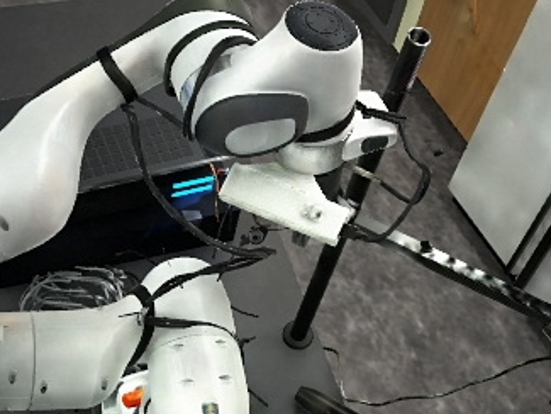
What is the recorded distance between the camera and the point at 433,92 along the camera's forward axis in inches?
126.03

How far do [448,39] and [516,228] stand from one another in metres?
0.597

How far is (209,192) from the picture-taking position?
1.802m

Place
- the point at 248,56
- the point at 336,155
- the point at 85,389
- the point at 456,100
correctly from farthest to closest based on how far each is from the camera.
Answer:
1. the point at 456,100
2. the point at 85,389
3. the point at 336,155
4. the point at 248,56

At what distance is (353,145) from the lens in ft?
3.671

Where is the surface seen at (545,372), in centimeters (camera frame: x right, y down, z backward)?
(70.1, 43.0, -282.2)

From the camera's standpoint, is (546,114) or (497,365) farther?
(497,365)

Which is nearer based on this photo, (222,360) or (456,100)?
(222,360)

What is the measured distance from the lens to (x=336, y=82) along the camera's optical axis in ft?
3.353

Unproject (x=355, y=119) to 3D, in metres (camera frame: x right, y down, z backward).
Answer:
(0.081, -0.089, -1.107)

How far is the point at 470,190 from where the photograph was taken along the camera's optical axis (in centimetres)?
293.0

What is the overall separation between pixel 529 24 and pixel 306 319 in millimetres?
1136

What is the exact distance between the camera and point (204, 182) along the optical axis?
177.7 cm

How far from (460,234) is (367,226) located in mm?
1680

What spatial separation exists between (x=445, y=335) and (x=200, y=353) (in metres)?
1.714

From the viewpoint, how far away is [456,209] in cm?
310.7

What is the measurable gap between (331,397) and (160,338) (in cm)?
50.7

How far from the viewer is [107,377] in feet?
3.926

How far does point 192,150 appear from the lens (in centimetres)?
179.5

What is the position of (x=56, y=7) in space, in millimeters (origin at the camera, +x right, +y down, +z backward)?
(-426, -388, -2120)

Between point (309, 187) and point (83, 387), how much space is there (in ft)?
1.097

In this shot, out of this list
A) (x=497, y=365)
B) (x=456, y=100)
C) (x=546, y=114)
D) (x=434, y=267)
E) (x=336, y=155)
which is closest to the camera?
(x=336, y=155)

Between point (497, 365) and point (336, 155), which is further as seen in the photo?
point (497, 365)
